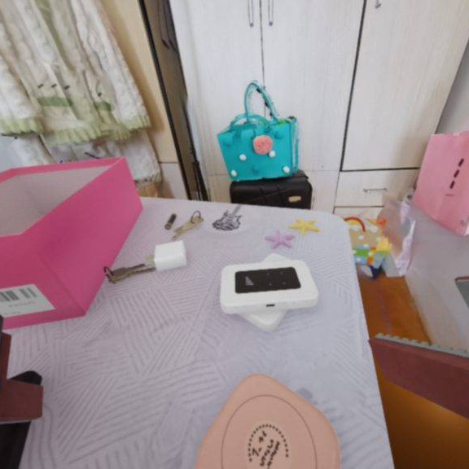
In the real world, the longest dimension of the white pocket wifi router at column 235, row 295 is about 9.4 cm.
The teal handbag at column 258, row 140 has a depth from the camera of 81.5 cm.
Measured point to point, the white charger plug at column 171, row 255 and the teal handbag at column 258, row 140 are 67.5 cm apart.
